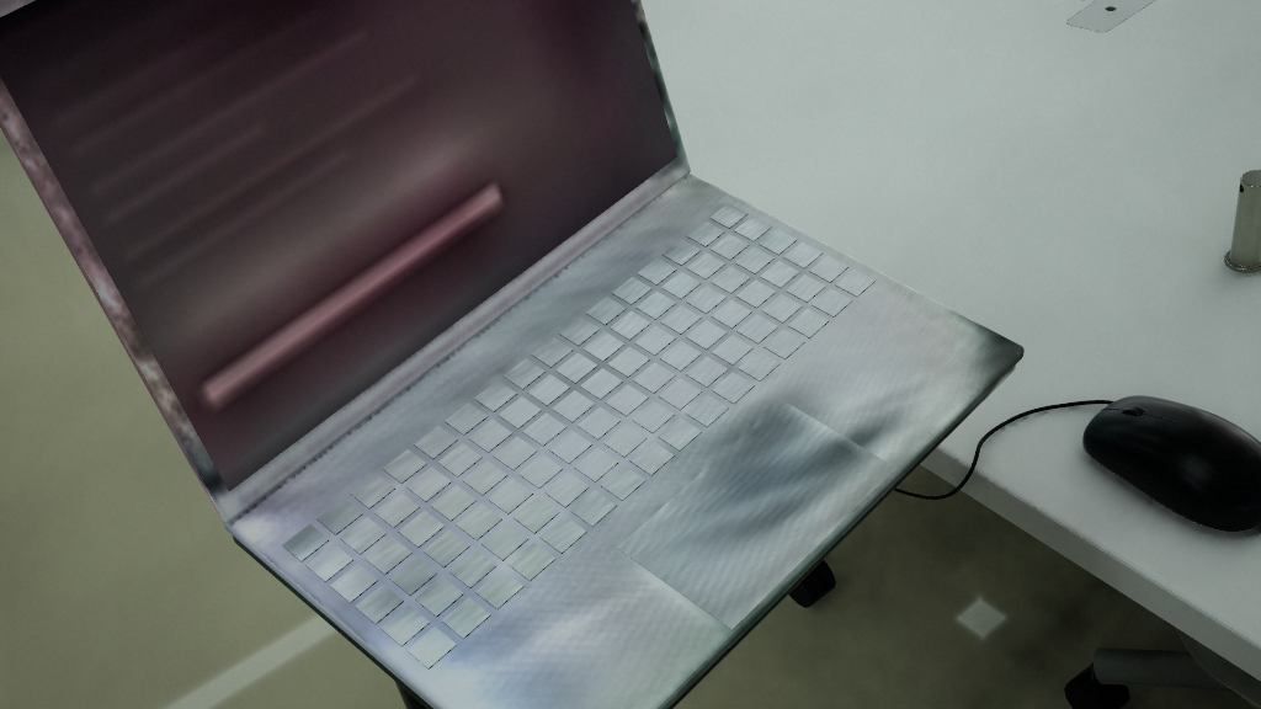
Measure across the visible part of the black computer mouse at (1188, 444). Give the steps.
Actual span ≈ 5.9 cm
Opposite edges: (1159, 503), (1205, 411)
Span in pixels = √((1205 - 1159)² + (503 - 411)²) = 103 px
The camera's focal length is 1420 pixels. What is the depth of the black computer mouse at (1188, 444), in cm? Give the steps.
Depth = focal length · actual span / span in pixels = 1420 · 5.9 / 103 = 81.3 cm
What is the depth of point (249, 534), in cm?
61.2
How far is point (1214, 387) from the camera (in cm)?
85.4
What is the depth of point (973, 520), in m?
1.775
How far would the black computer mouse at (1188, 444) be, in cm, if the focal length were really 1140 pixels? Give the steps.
Depth = focal length · actual span / span in pixels = 1140 · 5.9 / 103 = 65.3 cm
